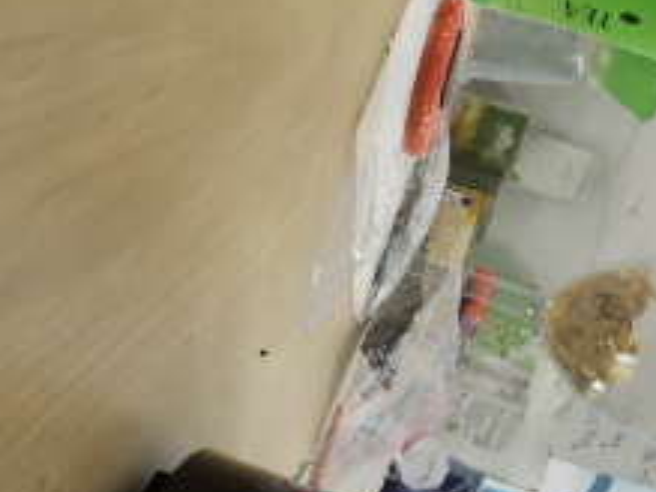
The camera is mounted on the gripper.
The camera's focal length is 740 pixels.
Seen from the camera, pixel column 259, row 397 lies at a depth of 10.0 inches.
Seen from the camera, pixel column 645, row 70 lies at a depth of 22.5 inches.
Seen from the camera, pixel column 274, row 301 lies at a depth of 8.9 inches.
Seen from the camera, the red lid @ column 438, row 37 lies at a depth of 14.0 inches.
